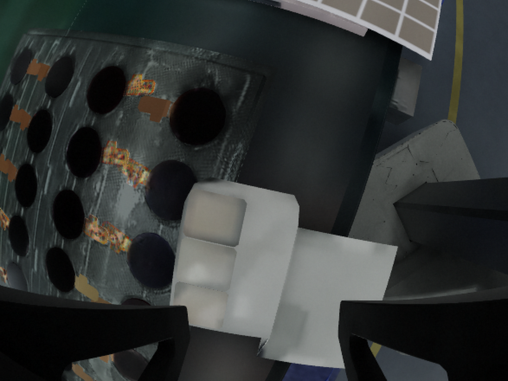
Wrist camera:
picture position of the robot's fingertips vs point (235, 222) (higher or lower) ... Lower
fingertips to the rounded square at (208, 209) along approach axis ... 57 mm
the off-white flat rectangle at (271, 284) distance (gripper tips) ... 66 mm
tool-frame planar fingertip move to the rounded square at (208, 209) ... Left 32 mm and up 36 mm
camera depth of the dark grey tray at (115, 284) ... 168 mm
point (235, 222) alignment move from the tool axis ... Left 17 mm and up 28 mm
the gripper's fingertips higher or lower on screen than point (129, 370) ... Higher
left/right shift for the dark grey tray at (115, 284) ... Left 120 mm
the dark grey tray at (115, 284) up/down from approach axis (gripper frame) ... Down 29 mm
